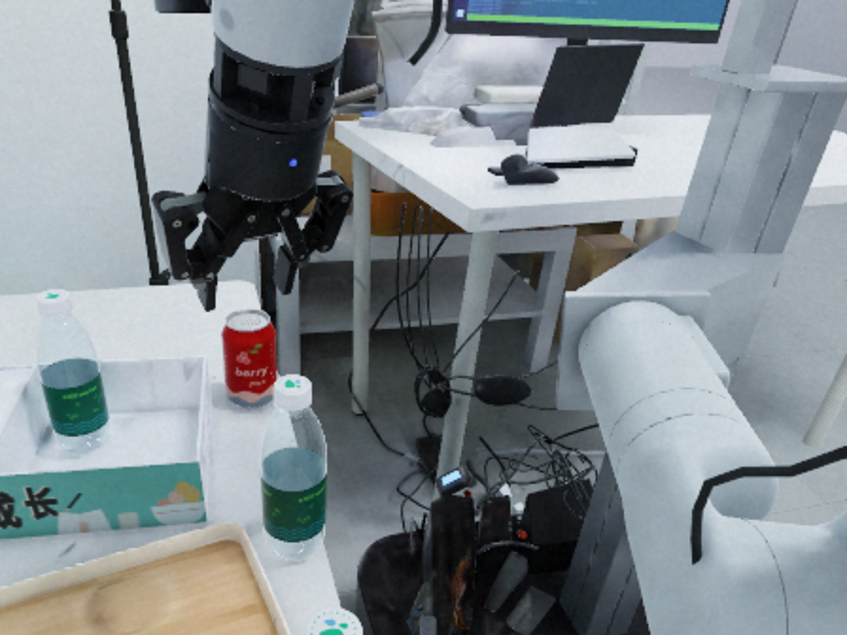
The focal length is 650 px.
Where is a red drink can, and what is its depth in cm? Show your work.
Location: (250, 369)
Opposite edges: (247, 310), (251, 408)
Span in pixels = √((251 − 247)² + (408 − 310)²) = 98 px
Actual span ≈ 12.2 cm
Depth = focal length × actual span / span in pixels = 650 × 12.2 / 98 = 80.9 cm
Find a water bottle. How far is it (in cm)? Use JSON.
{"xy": [57, 369], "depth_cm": 66.6}
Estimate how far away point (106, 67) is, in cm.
126.5
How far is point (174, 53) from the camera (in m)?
1.28
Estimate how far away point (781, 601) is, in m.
0.29
